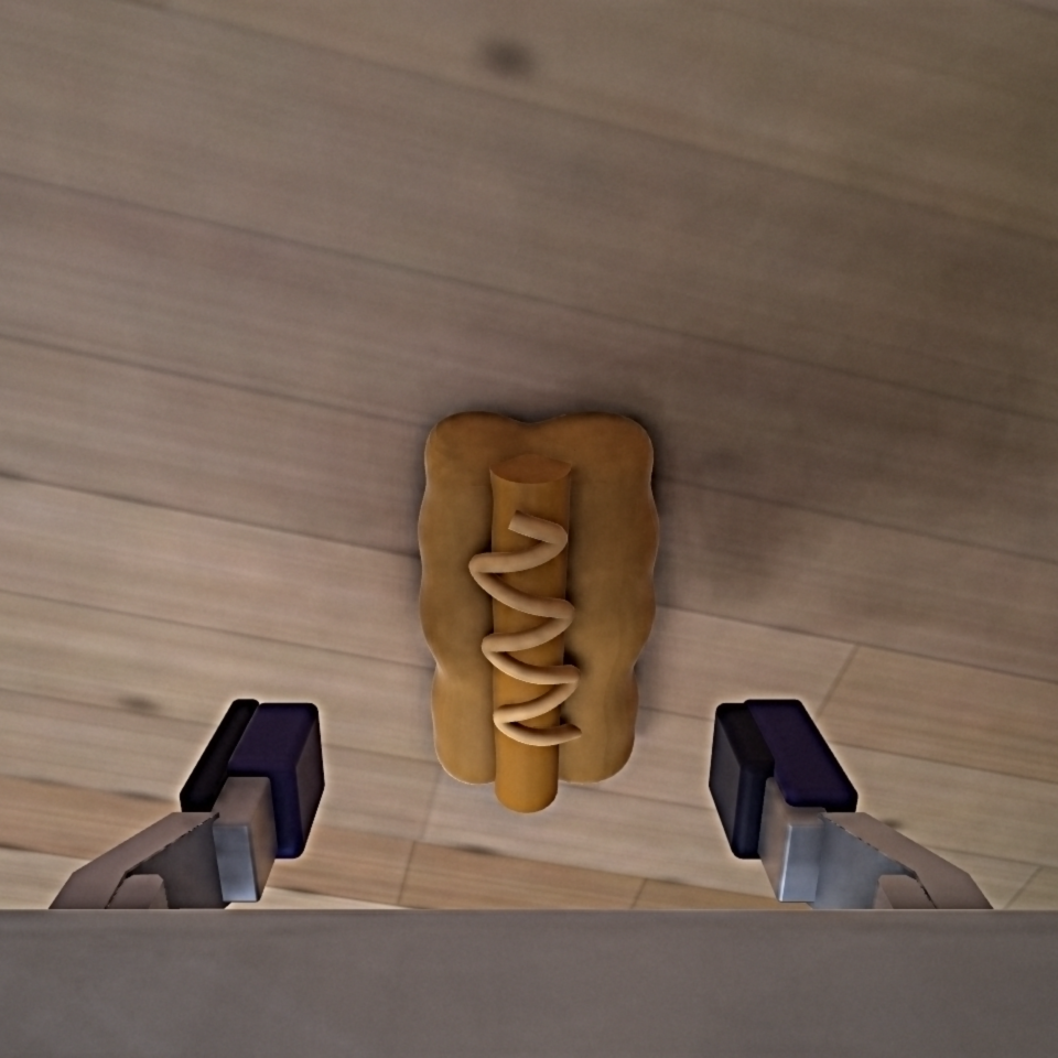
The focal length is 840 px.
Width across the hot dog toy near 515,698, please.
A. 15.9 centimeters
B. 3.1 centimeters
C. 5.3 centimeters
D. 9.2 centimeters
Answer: C
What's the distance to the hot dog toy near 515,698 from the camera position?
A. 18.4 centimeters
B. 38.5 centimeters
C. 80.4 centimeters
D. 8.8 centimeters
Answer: A
